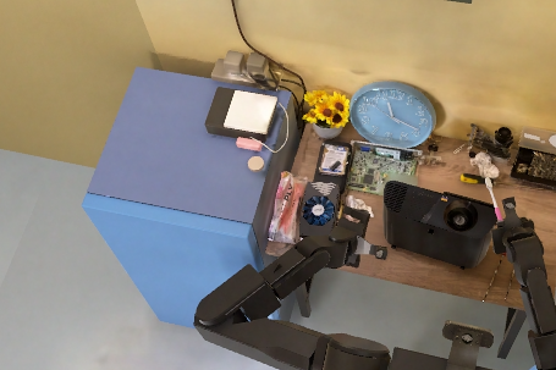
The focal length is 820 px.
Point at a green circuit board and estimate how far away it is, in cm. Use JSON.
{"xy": [403, 167], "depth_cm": 244.0}
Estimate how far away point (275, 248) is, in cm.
236.7
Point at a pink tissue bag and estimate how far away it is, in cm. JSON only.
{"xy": [280, 224], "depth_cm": 232.6}
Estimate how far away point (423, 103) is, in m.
2.296
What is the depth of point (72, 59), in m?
2.646
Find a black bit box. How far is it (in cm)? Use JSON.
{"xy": [549, 143], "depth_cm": 234.7}
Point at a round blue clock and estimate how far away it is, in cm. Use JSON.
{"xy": [395, 114], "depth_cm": 235.6}
